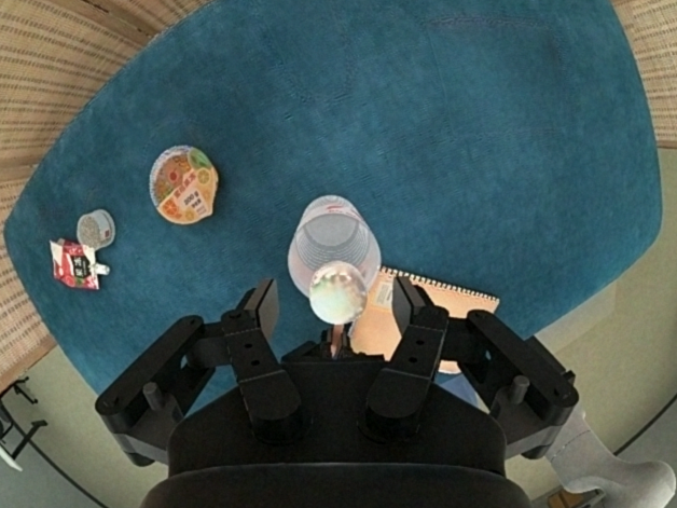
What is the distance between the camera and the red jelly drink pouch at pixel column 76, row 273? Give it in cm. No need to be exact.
36 cm
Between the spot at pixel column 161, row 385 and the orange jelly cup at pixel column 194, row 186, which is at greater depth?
The orange jelly cup at pixel column 194, row 186
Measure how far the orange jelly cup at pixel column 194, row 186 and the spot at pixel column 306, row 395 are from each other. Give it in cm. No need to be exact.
30 cm
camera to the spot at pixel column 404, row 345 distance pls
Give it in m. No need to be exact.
0.08 m
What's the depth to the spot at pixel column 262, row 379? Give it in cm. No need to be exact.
6 cm
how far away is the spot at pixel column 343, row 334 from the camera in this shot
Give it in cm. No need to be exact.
38 cm
